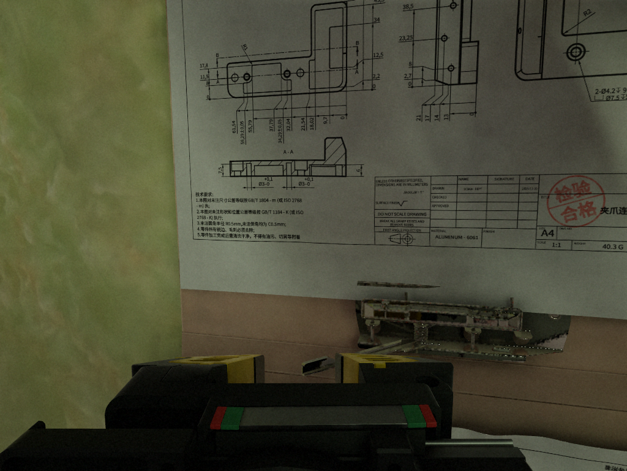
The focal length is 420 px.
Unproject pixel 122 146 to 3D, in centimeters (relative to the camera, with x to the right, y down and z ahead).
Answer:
(-11.1, -5.2, 24.3)

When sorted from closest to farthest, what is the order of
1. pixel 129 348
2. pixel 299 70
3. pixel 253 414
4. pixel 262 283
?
pixel 253 414 < pixel 299 70 < pixel 262 283 < pixel 129 348

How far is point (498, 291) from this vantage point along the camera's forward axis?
198 millimetres

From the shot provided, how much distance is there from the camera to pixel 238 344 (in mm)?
239

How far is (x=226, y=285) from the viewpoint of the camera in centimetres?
23.5

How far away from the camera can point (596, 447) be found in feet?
0.65

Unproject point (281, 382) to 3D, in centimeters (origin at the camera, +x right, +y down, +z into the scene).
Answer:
(-1.8, 8.2, 23.3)

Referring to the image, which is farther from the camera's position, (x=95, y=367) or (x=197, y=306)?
(x=95, y=367)

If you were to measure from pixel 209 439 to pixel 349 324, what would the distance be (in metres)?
0.15

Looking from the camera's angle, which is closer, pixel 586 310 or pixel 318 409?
pixel 318 409

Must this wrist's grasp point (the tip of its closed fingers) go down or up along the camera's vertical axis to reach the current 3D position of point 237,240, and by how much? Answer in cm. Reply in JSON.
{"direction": "up", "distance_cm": 5.3}

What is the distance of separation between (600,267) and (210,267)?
193 millimetres

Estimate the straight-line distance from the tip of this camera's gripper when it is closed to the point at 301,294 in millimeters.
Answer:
53

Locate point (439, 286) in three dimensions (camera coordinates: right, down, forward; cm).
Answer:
(6.2, 2.5, 20.5)

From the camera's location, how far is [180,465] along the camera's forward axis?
2.89 inches

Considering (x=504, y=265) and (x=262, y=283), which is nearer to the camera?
(x=504, y=265)

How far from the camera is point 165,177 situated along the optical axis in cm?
23.9

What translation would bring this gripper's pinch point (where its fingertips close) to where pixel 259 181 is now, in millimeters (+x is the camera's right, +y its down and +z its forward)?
(-23, -85, 45)

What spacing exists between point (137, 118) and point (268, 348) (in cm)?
15.0

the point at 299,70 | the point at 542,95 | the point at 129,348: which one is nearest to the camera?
the point at 542,95

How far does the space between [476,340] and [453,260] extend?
0.137 ft

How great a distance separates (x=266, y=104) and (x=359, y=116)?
0.05 metres

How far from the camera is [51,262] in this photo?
0.876 ft

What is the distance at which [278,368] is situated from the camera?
234mm

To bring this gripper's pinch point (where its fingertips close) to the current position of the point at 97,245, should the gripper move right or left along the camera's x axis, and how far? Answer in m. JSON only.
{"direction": "left", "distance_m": 0.127}

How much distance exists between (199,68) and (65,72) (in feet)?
0.29

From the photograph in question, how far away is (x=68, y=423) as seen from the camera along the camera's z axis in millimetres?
282
